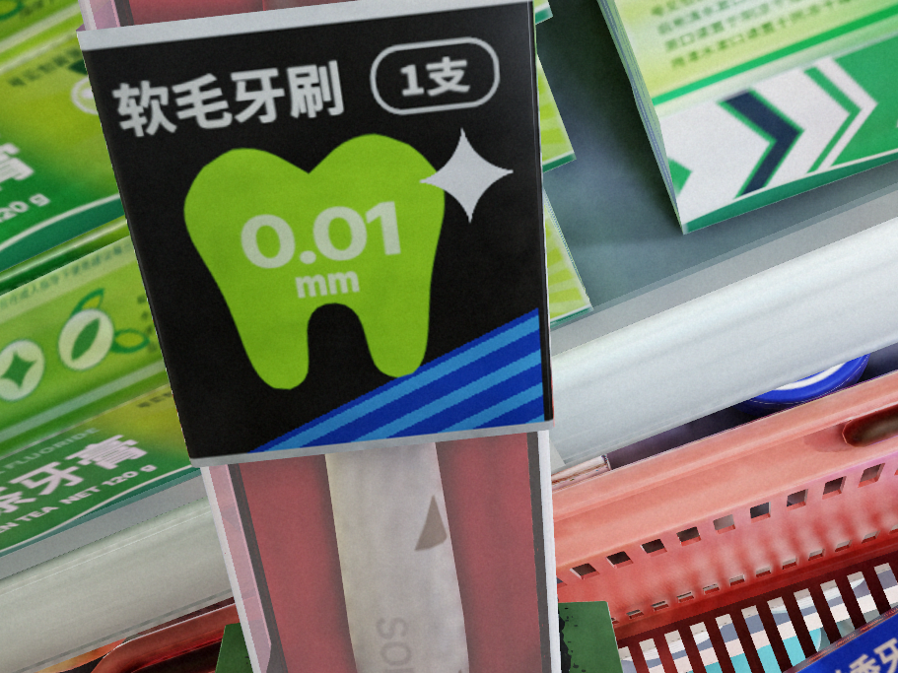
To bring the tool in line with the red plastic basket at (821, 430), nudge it right.
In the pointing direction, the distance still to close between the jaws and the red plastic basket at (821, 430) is 21.0 centimetres.
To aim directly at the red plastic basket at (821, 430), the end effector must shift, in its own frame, down.
